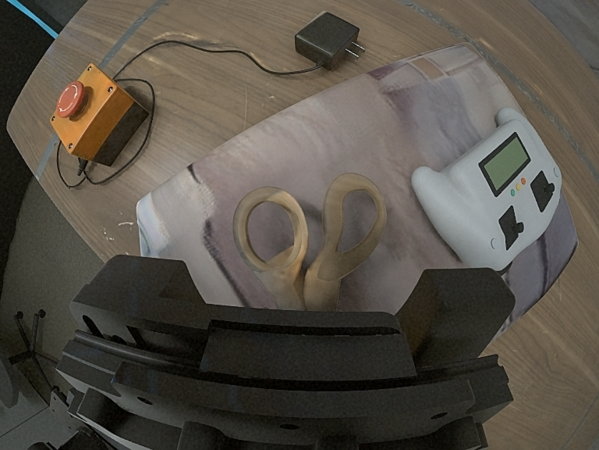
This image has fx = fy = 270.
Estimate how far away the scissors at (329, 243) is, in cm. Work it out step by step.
Actual span ≈ 8.2 cm
Endpoints: (241, 258), (382, 235)
Span in the image = √((382 - 241)² + (258 - 235)²) = 143 px
Distance from the camera = focal length × actual span / span in the image = 270 × 8.2 / 143 = 15.5 cm
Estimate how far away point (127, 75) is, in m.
0.24
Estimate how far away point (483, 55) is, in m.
0.24
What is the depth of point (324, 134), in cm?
20.0
